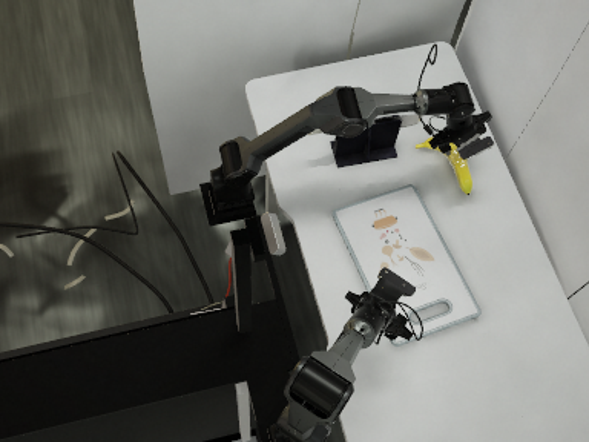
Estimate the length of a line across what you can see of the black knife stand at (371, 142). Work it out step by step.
Physical span ≈ 16.8 cm
Opposite edges: (331, 150), (397, 138)
Span in the image = √((397 - 331)² + (150 - 138)²) = 67 px
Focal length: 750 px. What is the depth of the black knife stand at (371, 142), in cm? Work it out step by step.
Distance from the camera = focal length × physical span / span in the image = 750 × 16.8 / 67 = 188.1 cm
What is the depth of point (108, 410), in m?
1.63
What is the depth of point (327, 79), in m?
2.03
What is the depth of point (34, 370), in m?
1.67
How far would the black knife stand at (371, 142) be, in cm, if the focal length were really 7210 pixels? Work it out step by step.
Distance from the camera = focal length × physical span / span in the image = 7210 × 16.8 / 67 = 1807.9 cm
